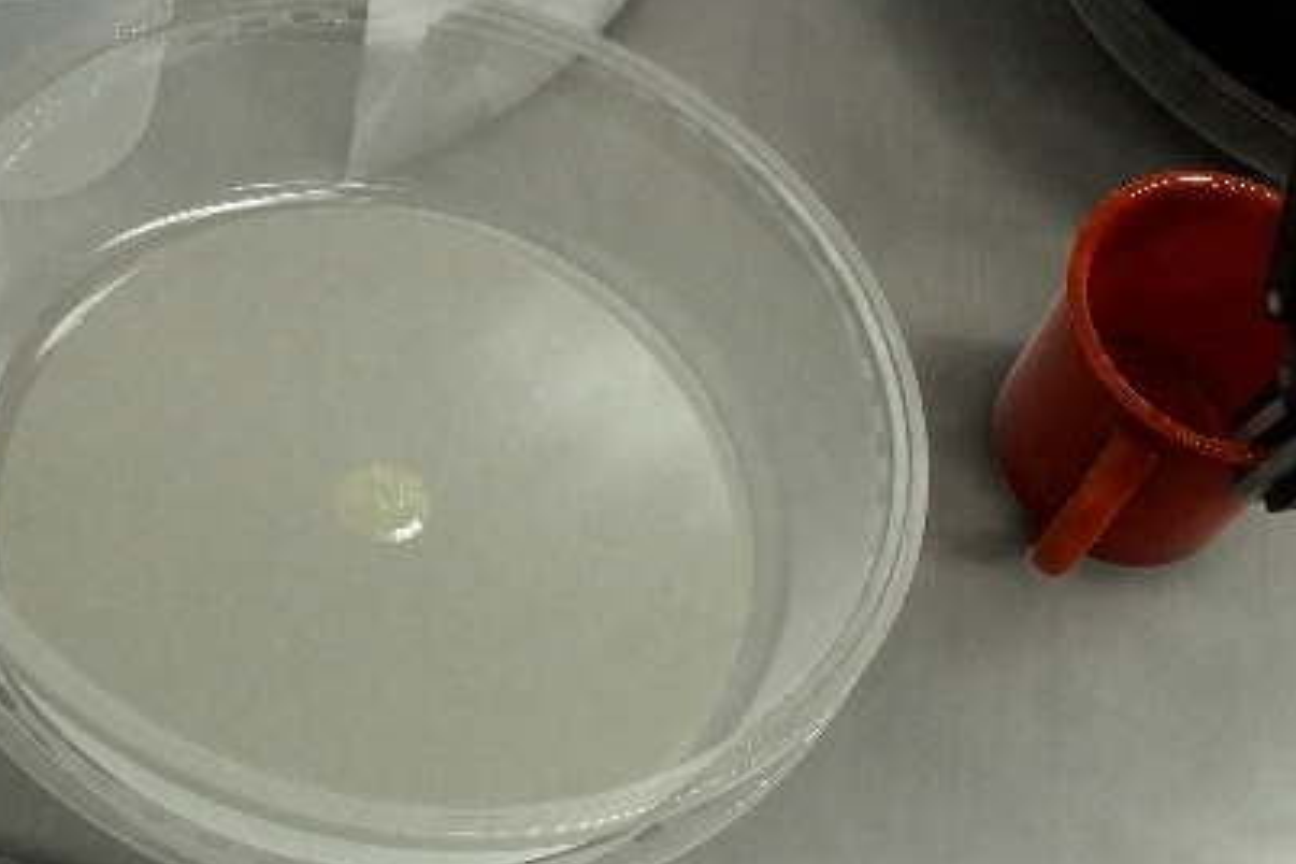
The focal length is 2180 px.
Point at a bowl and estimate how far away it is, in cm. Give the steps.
Position in the image: (359, 604)
Endpoints: (26, 48), (753, 776)
Apparent span = sqrt((753 - 26)^2 + (776 - 48)^2) = 1029 px
Real span ≈ 25.8 cm
Depth = focal length * real span / apparent span = 2180 * 25.8 / 1029 = 54.7 cm
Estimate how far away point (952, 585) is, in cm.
63.0
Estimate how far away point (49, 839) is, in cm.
55.0
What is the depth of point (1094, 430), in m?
0.593
